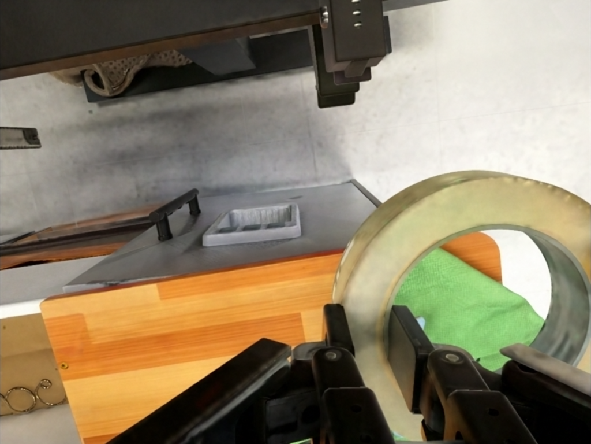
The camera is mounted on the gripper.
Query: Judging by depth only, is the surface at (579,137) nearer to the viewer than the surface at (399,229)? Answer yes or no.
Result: no
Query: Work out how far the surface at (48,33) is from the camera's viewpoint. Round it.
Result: 0.18 m
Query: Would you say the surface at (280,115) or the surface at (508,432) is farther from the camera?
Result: the surface at (280,115)
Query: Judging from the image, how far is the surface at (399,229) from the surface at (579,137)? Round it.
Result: 0.95 m
